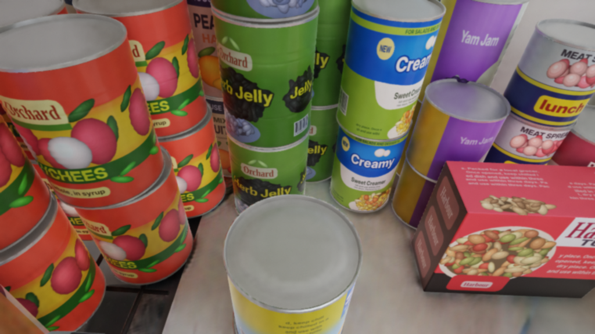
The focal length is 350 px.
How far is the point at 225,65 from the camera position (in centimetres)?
27.9

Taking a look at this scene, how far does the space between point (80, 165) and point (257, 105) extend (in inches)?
5.27

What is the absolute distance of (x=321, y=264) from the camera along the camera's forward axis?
18.3 cm

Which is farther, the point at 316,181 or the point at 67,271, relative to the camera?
the point at 316,181

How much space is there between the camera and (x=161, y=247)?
318mm

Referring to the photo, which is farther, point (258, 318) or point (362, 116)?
point (362, 116)

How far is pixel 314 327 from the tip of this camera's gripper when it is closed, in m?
0.100

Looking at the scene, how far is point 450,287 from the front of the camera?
0.336 m

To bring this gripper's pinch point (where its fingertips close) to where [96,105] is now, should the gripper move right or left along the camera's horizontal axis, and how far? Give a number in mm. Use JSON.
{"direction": "left", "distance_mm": 120}

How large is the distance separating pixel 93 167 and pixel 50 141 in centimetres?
2.9

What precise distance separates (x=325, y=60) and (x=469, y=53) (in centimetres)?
13.4

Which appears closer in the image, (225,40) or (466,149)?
(225,40)

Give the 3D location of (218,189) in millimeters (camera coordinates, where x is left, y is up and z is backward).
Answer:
(91, -27, -406)

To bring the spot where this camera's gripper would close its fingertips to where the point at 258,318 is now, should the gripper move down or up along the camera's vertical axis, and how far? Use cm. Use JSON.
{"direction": "down", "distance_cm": 2.7}

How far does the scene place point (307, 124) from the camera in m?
0.331

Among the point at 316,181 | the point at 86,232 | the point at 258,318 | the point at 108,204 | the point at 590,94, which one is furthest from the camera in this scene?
the point at 316,181

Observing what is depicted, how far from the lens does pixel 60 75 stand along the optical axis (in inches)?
7.64

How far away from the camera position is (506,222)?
0.876ft

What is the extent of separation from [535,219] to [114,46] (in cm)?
31.4

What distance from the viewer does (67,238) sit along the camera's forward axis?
27.5 cm

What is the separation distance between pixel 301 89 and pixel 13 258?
237mm

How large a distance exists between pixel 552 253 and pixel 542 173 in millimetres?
67

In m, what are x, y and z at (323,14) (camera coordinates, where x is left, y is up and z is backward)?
(-0.023, 0.135, -0.310)

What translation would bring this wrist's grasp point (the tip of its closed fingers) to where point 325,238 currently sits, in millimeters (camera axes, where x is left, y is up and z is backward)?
(-19, 9, -111)

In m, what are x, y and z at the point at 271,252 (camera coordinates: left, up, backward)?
(0.014, -0.046, -0.187)

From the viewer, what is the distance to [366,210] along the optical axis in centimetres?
41.1

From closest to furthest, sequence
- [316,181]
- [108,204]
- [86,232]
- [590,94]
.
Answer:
[108,204]
[590,94]
[86,232]
[316,181]
